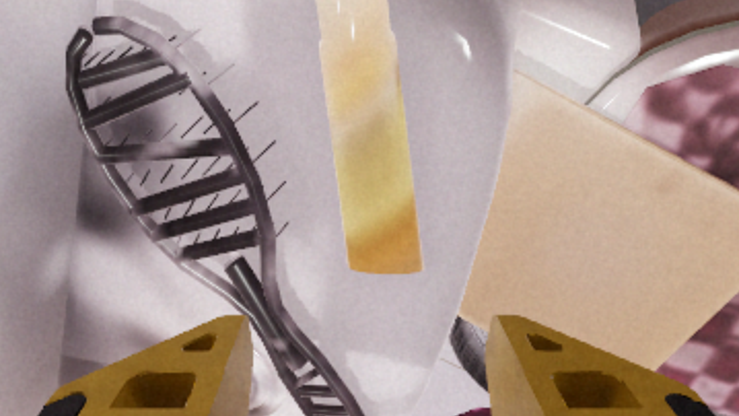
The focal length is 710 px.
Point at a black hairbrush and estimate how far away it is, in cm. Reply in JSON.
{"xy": [264, 318], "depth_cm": 27.4}
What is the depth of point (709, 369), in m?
0.644
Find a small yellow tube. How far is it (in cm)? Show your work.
Location: (367, 54)
Opposite edges: (329, 124), (405, 114)
Size in the image = √((405 - 329)² + (124 - 114)²) = 77 px
Actual size ≈ 2.4 cm
Distance from the camera = focal length · actual size / size in the image = 710 · 2.4 / 77 = 22.1 cm
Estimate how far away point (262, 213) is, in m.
0.248
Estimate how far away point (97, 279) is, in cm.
31.6
